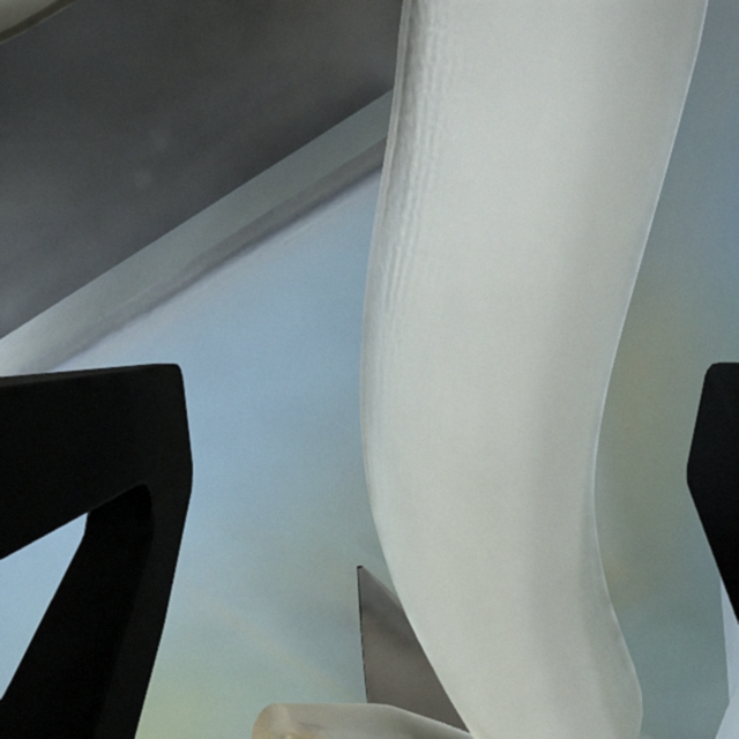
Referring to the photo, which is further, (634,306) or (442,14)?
(634,306)

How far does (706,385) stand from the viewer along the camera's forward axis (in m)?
0.077

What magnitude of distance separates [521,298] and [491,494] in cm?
3.6

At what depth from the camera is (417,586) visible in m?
0.147

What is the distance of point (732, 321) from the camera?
17.4 cm

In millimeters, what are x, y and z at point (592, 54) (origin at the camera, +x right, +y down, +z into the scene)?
(27, -38, 90)

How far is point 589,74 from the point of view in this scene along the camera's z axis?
9.1 cm

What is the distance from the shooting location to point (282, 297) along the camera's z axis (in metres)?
0.146

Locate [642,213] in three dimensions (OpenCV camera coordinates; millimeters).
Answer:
(39, -22, 106)

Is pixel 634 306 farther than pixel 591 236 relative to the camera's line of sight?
Yes

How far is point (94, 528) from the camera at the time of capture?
0.067 m

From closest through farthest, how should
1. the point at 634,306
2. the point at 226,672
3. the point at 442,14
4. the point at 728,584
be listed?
the point at 728,584
the point at 442,14
the point at 634,306
the point at 226,672

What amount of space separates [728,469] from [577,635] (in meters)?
0.092

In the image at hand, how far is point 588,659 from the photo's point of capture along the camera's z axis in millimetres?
159

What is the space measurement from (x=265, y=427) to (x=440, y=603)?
0.171ft

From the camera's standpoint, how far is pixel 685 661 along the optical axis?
0.842ft

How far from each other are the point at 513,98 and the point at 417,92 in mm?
14

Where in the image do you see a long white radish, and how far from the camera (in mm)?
(555, 192), 98 mm
